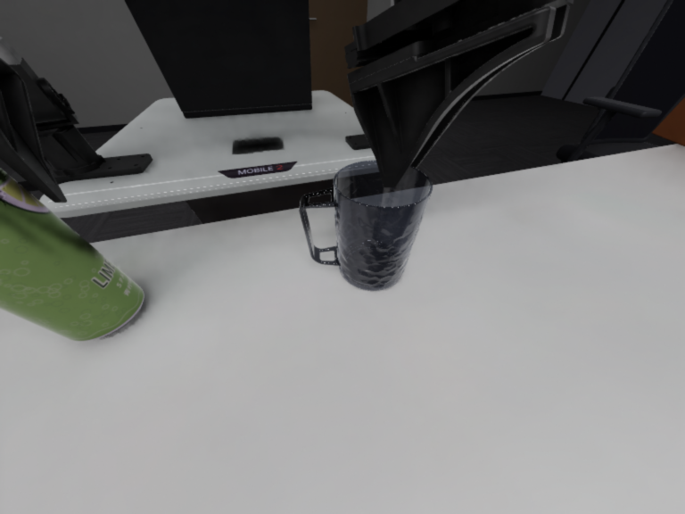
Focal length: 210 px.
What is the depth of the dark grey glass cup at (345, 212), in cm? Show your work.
True size ≈ 9.8 cm
Opposite edges: (301, 197), (415, 238)
Apparent size = √((415 - 301)² + (238 - 197)²) = 121 px
Depth = focal length · true size / apparent size = 210 · 9.8 / 121 = 17.0 cm
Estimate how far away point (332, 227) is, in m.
0.288
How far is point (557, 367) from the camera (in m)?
0.167
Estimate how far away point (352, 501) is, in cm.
12.0
